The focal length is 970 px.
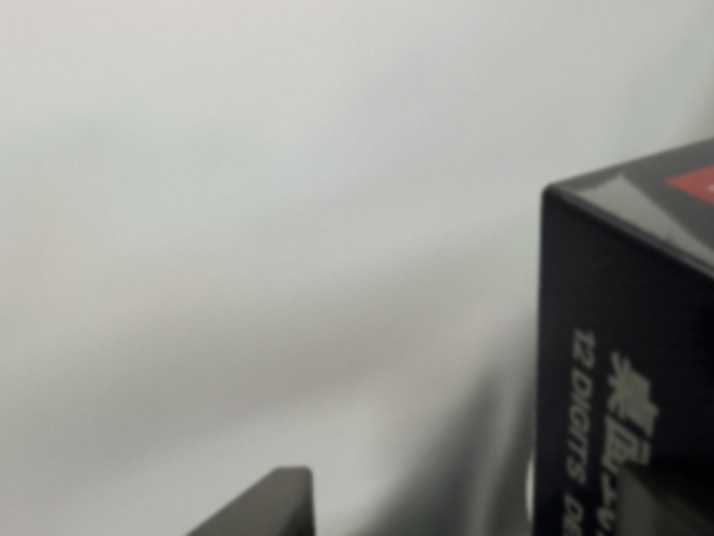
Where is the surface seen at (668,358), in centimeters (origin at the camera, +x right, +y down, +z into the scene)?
(3.1, 0.9, 9.4)

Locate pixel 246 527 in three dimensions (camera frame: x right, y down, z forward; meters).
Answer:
(-0.010, 0.023, 0.086)

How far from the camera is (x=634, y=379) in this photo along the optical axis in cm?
10.0

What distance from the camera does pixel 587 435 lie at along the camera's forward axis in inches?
4.34

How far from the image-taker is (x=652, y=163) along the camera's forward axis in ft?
0.357

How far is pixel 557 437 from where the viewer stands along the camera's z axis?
0.116 metres

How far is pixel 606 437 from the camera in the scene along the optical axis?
107 mm

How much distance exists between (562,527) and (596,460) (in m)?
0.016

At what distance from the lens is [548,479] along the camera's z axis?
12.1cm

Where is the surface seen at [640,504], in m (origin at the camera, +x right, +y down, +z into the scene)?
(0.029, 0.024, 0.097)

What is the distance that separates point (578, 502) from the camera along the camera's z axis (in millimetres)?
116

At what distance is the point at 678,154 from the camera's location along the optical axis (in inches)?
4.37

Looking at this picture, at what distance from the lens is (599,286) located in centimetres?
10.1
